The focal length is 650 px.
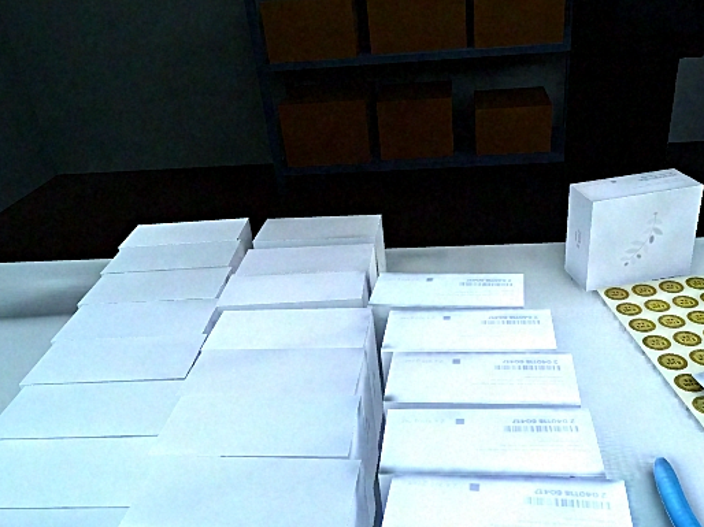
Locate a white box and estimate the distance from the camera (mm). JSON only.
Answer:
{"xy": [436, 513], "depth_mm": 271}

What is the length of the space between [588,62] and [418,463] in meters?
0.905

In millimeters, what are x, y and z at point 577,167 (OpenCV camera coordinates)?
(411, -174, 1182)

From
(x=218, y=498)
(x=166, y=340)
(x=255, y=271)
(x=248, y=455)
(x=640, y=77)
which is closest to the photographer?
(x=218, y=498)

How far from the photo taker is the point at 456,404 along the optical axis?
1.098 ft

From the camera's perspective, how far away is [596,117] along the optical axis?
43.87 inches

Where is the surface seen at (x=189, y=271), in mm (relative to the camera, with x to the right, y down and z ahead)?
(-124, 7, 509)

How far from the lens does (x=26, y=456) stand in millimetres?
337

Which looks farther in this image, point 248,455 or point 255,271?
point 255,271

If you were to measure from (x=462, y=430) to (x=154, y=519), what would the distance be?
14.8cm

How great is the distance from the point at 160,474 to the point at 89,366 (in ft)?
0.398

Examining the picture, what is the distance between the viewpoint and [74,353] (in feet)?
1.381

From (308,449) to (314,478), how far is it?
0.020 metres

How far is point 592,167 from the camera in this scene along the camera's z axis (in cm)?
115.4

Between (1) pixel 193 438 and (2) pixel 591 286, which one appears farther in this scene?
(2) pixel 591 286

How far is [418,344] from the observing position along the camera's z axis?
38.6 cm

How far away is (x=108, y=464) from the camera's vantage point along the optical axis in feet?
1.062

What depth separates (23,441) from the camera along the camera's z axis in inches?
13.70
